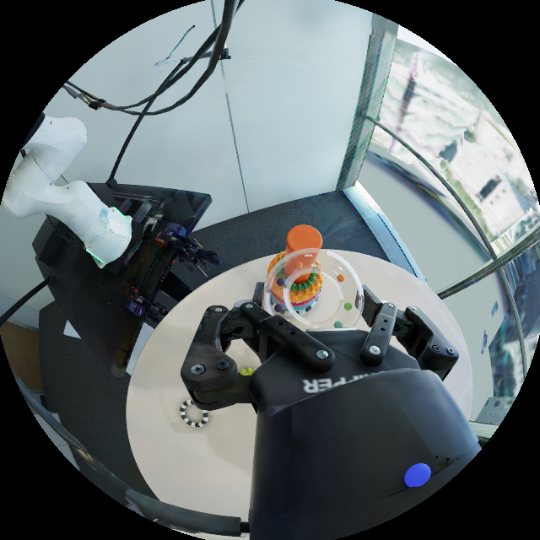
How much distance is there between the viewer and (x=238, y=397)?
6.8 centimetres

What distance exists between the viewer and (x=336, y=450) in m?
0.024

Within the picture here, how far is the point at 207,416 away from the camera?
27.7 centimetres

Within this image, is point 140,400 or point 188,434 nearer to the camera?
point 188,434

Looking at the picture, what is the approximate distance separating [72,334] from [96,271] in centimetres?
65.9

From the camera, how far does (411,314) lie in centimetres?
10.3

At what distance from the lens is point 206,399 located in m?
0.066

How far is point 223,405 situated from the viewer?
0.072 meters

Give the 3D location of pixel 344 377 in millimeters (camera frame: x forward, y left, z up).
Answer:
(66, -31, -44)

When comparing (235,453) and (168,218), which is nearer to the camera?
(235,453)

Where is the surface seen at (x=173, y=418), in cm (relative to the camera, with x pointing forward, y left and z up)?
(27.5, 20.0, -30.6)

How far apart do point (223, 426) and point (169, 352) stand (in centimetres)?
18.7

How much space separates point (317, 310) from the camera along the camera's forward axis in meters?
0.364

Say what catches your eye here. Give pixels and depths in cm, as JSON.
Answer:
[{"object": "orange ring", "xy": [303, 294], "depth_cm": 27.4}]

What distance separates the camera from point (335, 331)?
0.316 ft

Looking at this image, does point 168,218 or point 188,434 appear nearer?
point 188,434

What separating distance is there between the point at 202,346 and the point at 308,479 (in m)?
0.071

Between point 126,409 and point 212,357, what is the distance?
0.467 m
